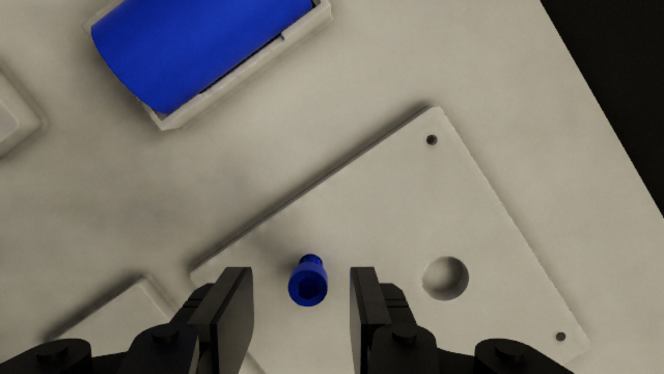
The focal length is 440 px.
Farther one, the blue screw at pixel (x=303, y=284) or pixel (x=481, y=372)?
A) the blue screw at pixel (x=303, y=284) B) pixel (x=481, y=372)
A)
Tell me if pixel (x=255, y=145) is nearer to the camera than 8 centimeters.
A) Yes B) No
B)
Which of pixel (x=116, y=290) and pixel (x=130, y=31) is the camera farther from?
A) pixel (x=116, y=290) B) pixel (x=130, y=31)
A)
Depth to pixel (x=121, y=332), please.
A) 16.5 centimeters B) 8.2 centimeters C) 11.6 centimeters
A)
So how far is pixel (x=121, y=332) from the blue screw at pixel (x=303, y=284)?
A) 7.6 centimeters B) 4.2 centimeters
A)
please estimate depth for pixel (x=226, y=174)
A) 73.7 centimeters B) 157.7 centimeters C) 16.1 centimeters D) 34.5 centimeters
C)
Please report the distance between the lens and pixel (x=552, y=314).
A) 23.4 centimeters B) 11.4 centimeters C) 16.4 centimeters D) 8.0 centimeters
C)
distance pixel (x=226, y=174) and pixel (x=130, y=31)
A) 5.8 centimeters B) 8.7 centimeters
A)
